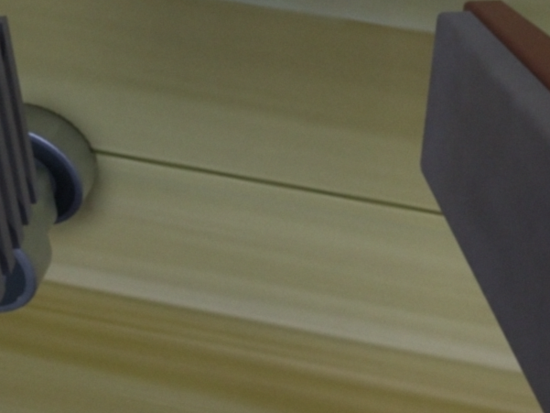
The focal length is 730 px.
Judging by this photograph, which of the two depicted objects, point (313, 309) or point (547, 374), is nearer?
point (547, 374)

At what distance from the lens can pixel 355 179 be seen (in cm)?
18.8

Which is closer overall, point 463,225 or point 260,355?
point 463,225

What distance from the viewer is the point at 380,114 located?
0.17 meters

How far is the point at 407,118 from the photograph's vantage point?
0.17 metres

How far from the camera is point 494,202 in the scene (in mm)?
59

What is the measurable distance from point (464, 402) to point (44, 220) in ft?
0.48

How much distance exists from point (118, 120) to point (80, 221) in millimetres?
42

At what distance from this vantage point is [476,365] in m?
0.23

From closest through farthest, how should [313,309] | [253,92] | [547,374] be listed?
1. [547,374]
2. [253,92]
3. [313,309]

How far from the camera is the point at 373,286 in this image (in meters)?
0.21

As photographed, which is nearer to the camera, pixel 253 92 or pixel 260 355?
pixel 253 92

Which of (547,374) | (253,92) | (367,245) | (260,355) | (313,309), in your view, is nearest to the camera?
(547,374)

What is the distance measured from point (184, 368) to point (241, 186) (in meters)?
0.09

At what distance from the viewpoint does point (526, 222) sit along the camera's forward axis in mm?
53

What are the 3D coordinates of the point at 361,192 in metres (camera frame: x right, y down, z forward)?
(0.022, -0.004, 0.191)

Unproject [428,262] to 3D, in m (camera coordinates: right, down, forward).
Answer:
(0.042, 0.015, 0.205)

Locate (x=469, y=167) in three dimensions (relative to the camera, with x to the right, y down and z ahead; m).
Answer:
(0.017, -0.004, 0.065)

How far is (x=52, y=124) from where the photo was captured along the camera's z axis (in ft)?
0.60

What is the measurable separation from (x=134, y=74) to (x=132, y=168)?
0.101 ft

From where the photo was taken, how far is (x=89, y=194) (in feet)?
0.68

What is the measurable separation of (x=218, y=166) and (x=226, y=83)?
2.6 centimetres

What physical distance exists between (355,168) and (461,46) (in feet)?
0.40
